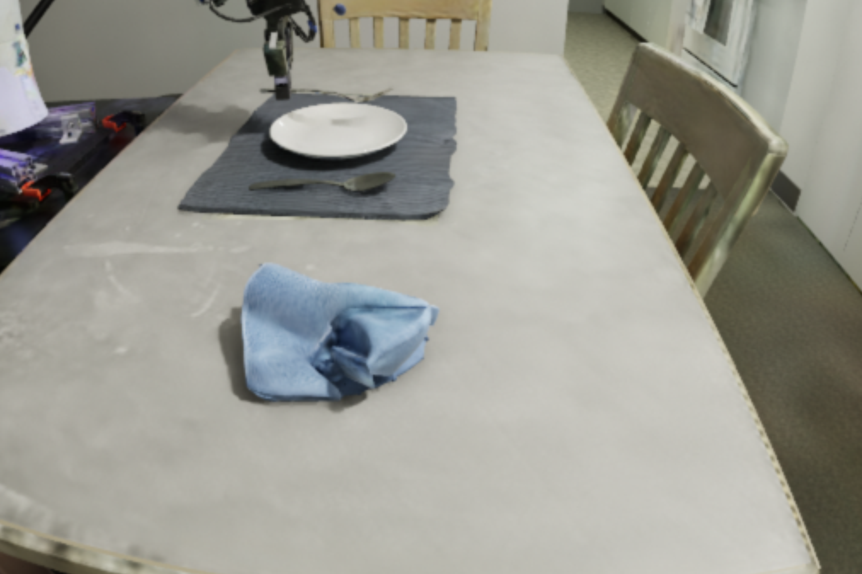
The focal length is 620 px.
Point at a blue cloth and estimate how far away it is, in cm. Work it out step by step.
Pixel: (288, 322)
Edges: (241, 325), (415, 365)
Size in pixels = √((415 − 241)² + (365 − 325)²) = 179 px
Real size ≈ 14.5 cm
Distance from the camera = focal length × real size / size in pixels = 620 × 14.5 / 179 = 50.2 cm
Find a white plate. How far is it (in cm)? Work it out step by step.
Pixel: (334, 137)
Edges: (269, 132), (405, 132)
Size in pixels = 405 − 269 = 136 px
Real size ≈ 19.3 cm
Distance from the camera = focal length × real size / size in pixels = 620 × 19.3 / 136 = 88.0 cm
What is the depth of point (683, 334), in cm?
52.8
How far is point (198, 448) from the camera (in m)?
0.407
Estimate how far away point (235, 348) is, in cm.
50.5
